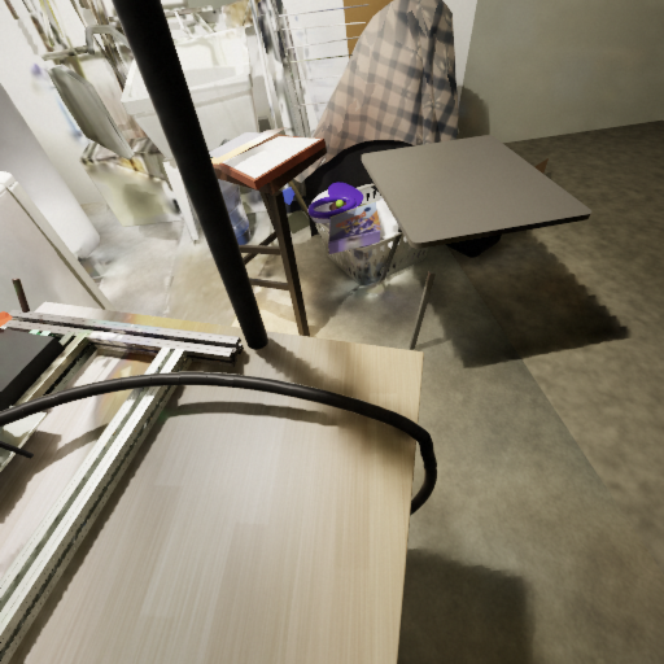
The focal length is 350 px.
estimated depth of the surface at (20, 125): 68.1 in
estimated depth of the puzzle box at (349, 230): 61.0 in
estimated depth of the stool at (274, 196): 42.9 in
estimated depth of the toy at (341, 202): 67.2 in
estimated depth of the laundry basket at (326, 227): 67.5 in
